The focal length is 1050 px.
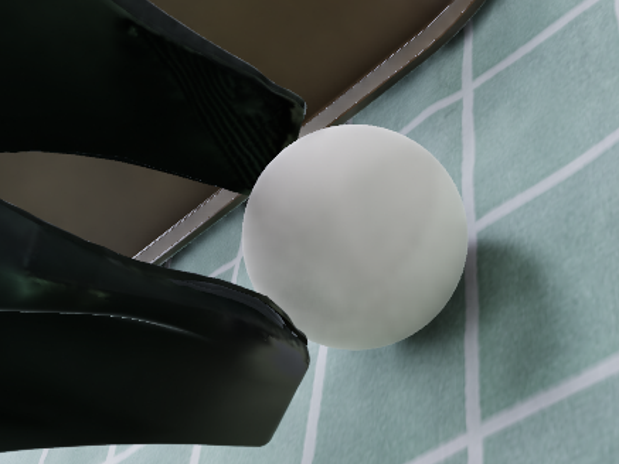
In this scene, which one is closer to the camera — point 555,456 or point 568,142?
point 555,456

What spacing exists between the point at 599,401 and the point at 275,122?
0.092 m

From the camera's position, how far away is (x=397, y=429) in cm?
17.8

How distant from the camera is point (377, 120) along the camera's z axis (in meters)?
0.259

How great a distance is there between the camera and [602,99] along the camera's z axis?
19.0cm

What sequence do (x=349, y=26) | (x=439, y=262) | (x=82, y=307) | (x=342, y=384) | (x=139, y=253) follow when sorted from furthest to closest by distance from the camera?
(x=139, y=253)
(x=349, y=26)
(x=342, y=384)
(x=439, y=262)
(x=82, y=307)

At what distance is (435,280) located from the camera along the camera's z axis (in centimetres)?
17.4

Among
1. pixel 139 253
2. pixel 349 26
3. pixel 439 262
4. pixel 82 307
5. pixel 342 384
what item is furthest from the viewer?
pixel 139 253

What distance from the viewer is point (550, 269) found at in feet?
0.566

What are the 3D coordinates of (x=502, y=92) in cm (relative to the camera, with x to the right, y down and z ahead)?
(4.1, -2.9, 22.1)

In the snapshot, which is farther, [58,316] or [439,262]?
[439,262]

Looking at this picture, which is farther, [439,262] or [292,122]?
[292,122]

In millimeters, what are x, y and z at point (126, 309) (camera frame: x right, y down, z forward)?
(-24, 10, 139)

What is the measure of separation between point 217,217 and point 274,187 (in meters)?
0.123

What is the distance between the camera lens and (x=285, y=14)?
0.272 metres

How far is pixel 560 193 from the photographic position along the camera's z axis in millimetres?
184

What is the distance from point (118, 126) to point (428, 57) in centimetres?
8.2

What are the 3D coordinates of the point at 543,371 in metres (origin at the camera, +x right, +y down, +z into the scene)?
(0.035, 0.021, 0.158)

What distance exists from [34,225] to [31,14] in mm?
75

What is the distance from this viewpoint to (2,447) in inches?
5.90

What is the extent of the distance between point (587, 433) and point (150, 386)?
62 mm

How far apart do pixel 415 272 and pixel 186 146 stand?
66mm

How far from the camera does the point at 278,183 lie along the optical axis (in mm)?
175
